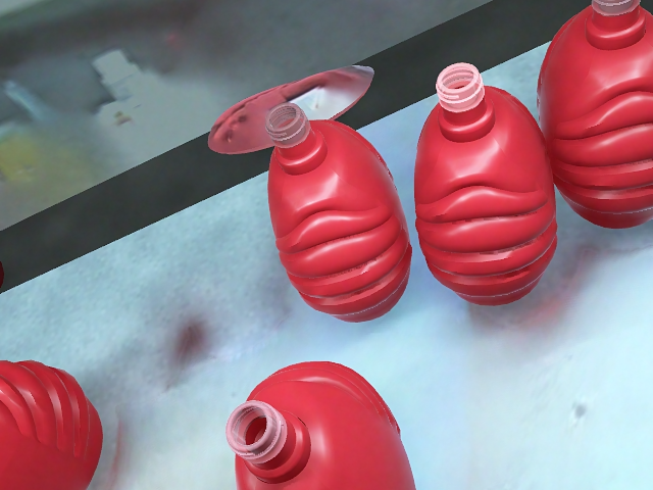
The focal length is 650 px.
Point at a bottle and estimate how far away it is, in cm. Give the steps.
Position in the image: (359, 253)
Edge pixels: (318, 119), (359, 322)
Apparent size = √((359 − 318)² + (322 − 119)²) = 207 px
True size ≈ 13.5 cm
Depth = focal length × true size ÷ apparent size = 650 × 13.5 ÷ 207 = 42.4 cm
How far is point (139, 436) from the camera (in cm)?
47.4
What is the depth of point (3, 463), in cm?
39.0
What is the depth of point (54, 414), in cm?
42.0
